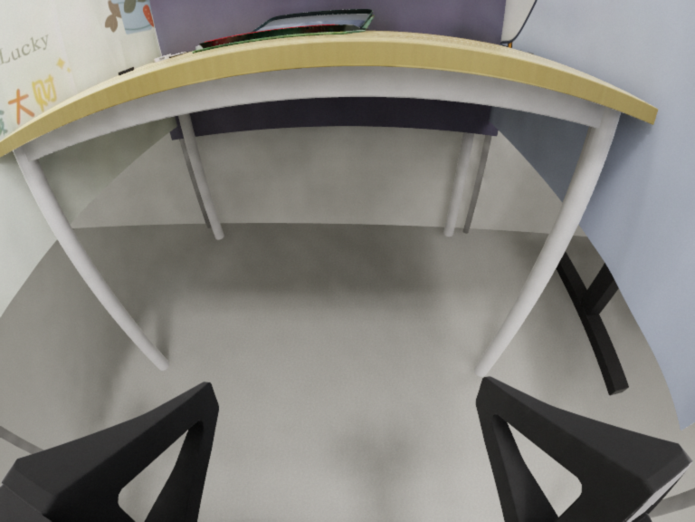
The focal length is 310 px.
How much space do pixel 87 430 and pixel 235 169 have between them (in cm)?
105.6

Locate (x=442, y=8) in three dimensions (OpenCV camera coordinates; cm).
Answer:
(25.6, -68.1, 61.1)

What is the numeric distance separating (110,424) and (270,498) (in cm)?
51.9

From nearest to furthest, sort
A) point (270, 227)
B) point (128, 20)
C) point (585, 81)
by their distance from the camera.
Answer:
point (585, 81), point (128, 20), point (270, 227)

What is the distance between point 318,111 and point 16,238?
854mm

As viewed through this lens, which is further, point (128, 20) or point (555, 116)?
point (128, 20)

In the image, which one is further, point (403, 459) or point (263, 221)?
point (263, 221)

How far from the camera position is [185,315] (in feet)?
3.010

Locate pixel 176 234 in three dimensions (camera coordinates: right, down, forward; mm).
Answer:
(-773, -120, 1241)

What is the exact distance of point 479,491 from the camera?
0.527 m

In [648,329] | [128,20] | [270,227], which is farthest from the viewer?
[270,227]

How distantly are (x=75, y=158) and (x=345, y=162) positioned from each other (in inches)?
33.51

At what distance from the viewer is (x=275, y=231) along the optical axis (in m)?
1.227

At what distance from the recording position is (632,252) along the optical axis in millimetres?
305

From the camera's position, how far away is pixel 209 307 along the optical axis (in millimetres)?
944

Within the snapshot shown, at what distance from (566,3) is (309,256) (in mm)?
1070

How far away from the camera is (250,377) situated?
30.28 inches

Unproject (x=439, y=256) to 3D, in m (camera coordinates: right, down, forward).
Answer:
(0.339, -0.018, 1.104)

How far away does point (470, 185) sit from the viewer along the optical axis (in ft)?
3.559

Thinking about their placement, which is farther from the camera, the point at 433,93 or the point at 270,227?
the point at 270,227

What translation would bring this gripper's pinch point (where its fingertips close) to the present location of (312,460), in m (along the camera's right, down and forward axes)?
(-0.081, 0.414, 0.508)

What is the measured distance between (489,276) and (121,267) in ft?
4.873

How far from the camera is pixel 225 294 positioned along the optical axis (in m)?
0.987

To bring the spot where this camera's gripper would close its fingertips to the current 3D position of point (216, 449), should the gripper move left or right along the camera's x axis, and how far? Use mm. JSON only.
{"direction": "left", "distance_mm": 322}

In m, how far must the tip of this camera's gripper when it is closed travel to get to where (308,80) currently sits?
0.303

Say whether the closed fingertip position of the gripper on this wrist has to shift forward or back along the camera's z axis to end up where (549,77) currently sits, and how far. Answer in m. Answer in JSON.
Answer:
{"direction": "forward", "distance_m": 0.126}

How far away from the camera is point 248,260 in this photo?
3.627 feet
